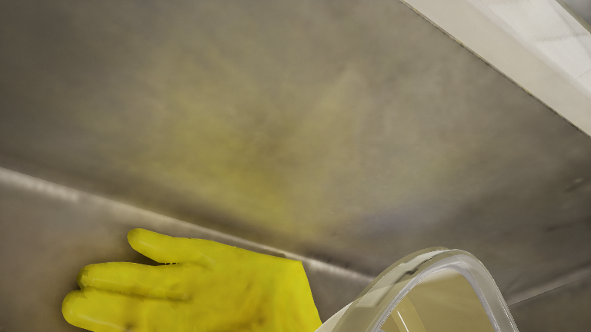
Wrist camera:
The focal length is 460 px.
If I'm looking through this camera, how far away is the surface at <244, 131>? Round it. Say it as you would aloud. Answer: Twenty-six centimetres.
Report the point-to-point distance between the surface at <137, 244> and the surface at <235, 196>. Round it. Say it as you would aloud. Answer: Seven centimetres.
Give an estimate of the distance between the surface at <244, 131> and the surface at <35, 123>. Round it. Say it as you would aloud. Answer: Eleven centimetres.
What's the z-distance of the surface at <238, 153> from the camera? Round it. Say it as you would aloud. Answer: Twenty-eight centimetres.
Camera distance of the surface at <235, 196>? Round it. Say it as you would aloud. Answer: Thirty-one centimetres.
Let me know the depth of the surface at <590, 40>. Round it. Say it as you would aloud. Answer: Thirty-seven centimetres.
